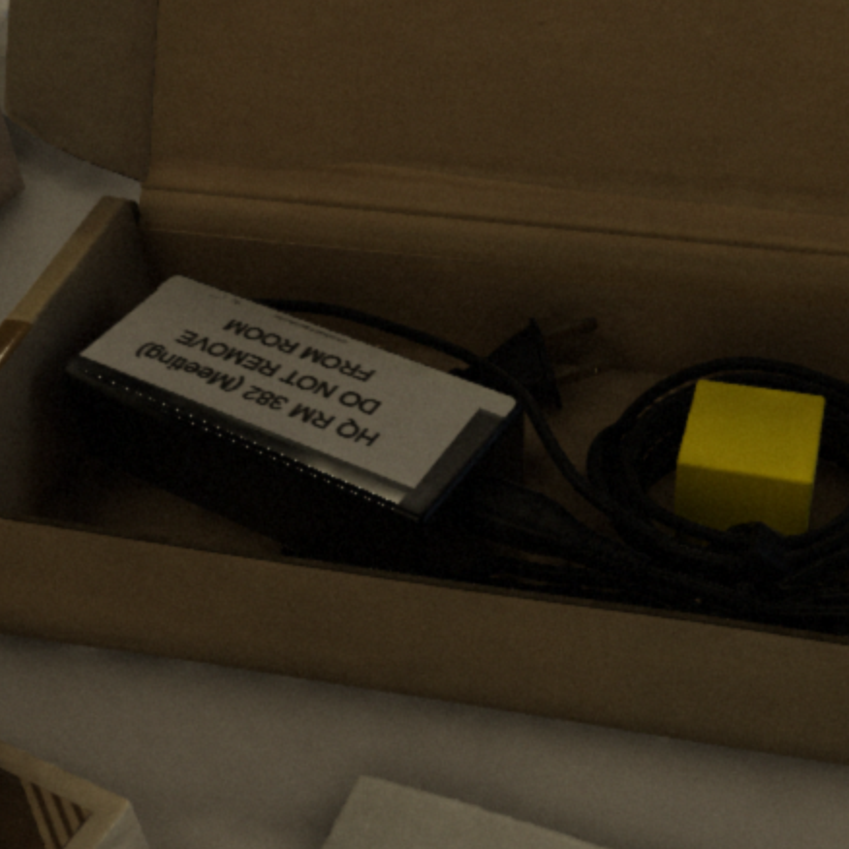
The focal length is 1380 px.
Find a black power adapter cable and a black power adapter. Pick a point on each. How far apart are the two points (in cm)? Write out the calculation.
Black power adapter cable: at (553, 450), depth: about 31.4 cm
Black power adapter: at (169, 417), depth: about 32.5 cm
Difference in the image plane: about 9.0 cm
Depth difference = 32.5 - 31.4 = 1.1 cm
Total distance = sqrt(difference in the image plane^2 + depth difference^2) = sqrt(9.0^2 + 1.1^2) = 9.1 cm
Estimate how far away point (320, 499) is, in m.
0.310
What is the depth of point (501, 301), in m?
0.377
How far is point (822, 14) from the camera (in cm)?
34.4
